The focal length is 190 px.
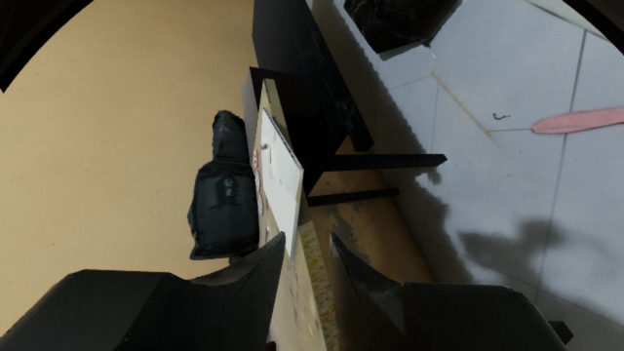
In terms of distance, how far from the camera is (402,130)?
32.88 inches

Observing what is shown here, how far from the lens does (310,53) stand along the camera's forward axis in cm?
46.9

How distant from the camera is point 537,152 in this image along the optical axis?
1.568 feet

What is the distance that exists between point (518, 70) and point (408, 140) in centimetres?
36.0

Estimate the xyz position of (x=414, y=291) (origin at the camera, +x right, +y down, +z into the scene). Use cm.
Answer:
(1.7, 1.9, 3.1)

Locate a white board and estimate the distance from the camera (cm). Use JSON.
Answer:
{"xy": [278, 179], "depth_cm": 24.6}

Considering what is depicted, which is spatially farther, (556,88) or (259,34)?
(259,34)

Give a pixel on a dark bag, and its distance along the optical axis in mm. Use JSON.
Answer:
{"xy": [223, 191], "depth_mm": 429}

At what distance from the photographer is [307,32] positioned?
0.472 metres

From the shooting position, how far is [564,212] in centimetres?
44.5

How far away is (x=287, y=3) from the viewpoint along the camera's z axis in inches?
24.06

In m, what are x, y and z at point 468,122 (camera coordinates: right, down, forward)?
(0.496, -0.168, 0.609)

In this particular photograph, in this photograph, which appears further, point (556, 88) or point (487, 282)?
point (487, 282)

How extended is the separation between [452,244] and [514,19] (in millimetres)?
669

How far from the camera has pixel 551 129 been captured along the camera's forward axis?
0.454m

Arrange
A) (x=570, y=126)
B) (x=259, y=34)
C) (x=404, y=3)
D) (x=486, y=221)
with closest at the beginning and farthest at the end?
1. (x=570, y=126)
2. (x=486, y=221)
3. (x=404, y=3)
4. (x=259, y=34)

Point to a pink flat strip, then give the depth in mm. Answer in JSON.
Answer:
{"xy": [565, 122], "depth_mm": 435}

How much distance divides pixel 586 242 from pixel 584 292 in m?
0.114

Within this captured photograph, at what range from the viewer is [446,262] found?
2.279 feet

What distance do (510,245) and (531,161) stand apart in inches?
9.21
